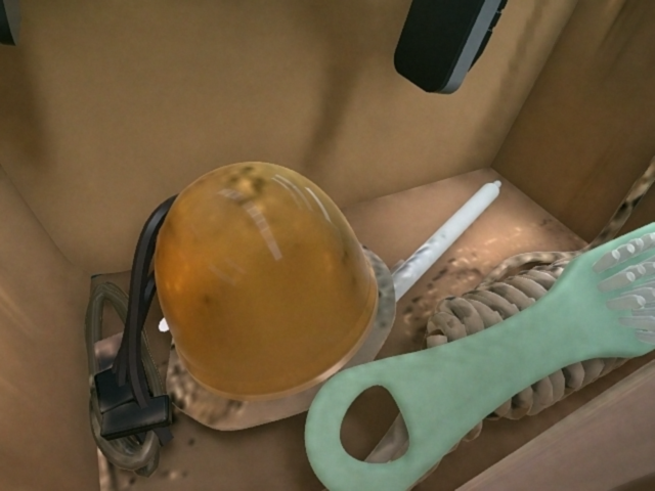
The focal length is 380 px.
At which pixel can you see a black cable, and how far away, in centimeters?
[144, 408], 11.1 centimeters

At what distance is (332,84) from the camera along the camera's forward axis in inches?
5.60

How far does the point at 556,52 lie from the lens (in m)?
0.176

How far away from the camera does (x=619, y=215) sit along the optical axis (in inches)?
6.41

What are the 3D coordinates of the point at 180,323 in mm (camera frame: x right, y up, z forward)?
(-41, -22, 106)

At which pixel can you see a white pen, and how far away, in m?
(401, 281), 0.155 m

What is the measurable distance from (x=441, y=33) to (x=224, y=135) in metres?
0.080

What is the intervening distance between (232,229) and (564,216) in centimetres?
17.7

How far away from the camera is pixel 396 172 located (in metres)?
0.195

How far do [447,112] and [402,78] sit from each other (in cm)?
3.6

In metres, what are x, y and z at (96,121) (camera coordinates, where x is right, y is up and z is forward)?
(-0.071, 0.038, 0.116)

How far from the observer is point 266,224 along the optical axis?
3.85 inches

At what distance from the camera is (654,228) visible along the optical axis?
0.130 m

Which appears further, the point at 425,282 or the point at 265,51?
the point at 425,282

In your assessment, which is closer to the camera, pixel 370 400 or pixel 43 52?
pixel 43 52

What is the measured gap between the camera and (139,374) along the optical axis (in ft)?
0.368

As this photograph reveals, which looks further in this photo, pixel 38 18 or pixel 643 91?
pixel 643 91

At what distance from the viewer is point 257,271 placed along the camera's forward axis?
0.096m

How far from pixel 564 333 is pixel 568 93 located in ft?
0.405
